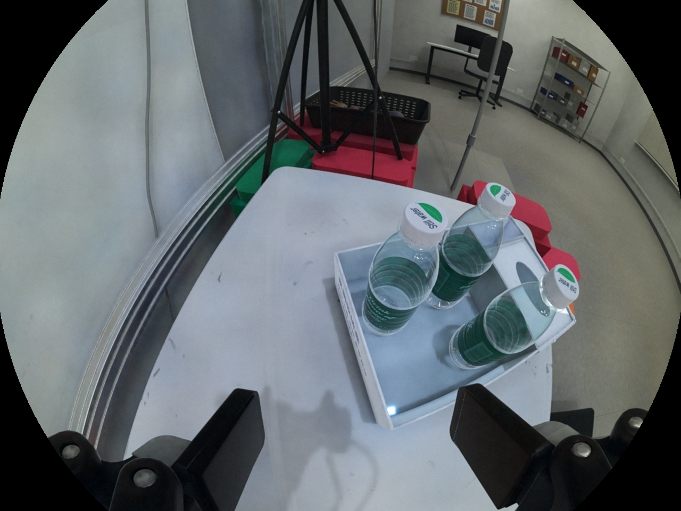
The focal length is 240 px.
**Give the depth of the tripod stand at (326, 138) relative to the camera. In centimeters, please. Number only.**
58.3

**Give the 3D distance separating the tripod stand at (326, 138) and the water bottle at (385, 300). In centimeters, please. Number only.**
52.4

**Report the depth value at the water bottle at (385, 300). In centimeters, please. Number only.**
20.3

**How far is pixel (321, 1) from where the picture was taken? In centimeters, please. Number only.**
28.4

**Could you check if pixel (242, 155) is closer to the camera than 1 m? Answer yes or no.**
yes

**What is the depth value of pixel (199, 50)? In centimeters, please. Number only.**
34.0

